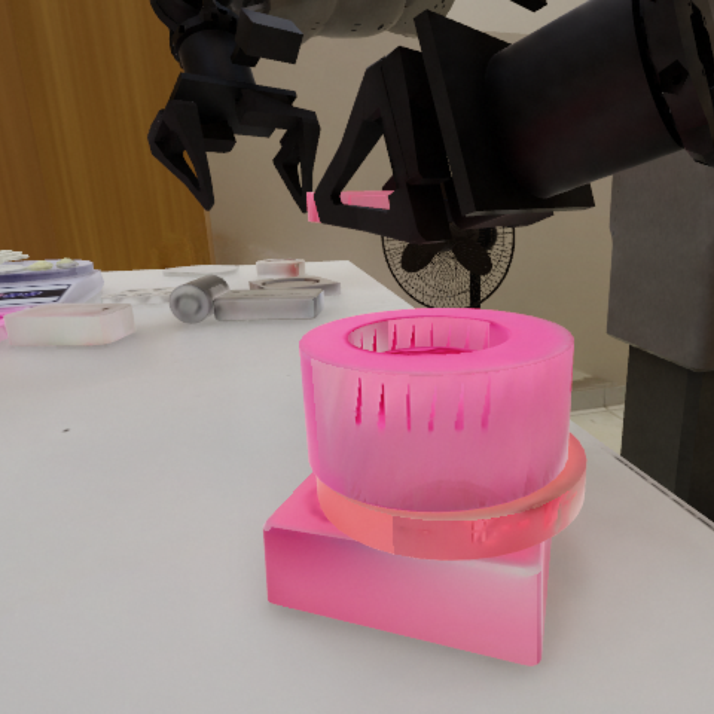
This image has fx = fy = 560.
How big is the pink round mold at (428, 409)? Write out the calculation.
Physical size ≈ 6.7 cm
Opposite edges: (304, 409), (569, 409)
Size in the image = 569 - 304 = 265 px
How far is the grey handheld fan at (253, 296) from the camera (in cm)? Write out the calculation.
Physical size ≈ 12.9 cm
Opposite edges: (169, 300), (324, 294)
Size in the image = √((324 - 169)² + (300 - 294)²) = 155 px
Distance = focal length · physical size / size in the image = 560 · 12.9 / 155 = 46.6 cm
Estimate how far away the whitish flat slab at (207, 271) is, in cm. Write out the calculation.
Physical size ≈ 10.2 cm
Opposite edges: (162, 271), (239, 271)
Size in the image = 239 - 162 = 77 px
Distance = focal length · physical size / size in the image = 560 · 10.2 / 77 = 74.2 cm
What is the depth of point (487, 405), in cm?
12.6
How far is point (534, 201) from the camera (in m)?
0.22
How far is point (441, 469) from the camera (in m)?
0.13
